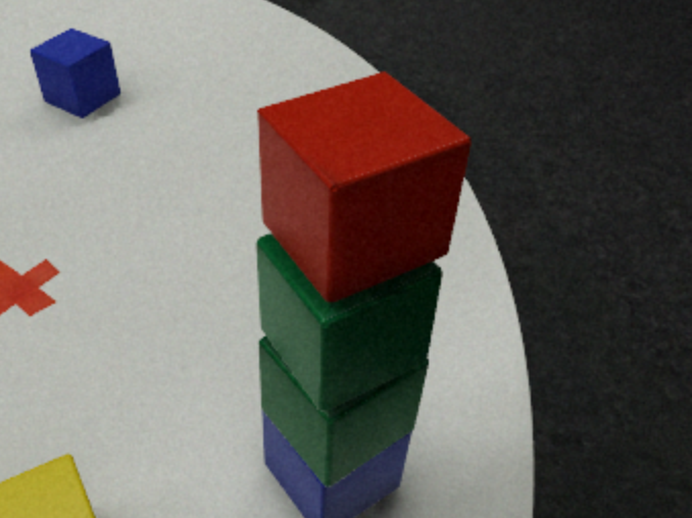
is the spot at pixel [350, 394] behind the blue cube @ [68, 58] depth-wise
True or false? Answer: false
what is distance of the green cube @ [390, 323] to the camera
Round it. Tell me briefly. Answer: Roughly 10 in from the viewpoint.
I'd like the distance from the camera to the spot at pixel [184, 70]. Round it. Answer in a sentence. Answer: It's about 25 in away.
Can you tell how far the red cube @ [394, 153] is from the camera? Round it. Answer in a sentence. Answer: It's roughly 8 in from the lens.
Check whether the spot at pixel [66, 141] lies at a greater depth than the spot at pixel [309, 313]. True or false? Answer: true
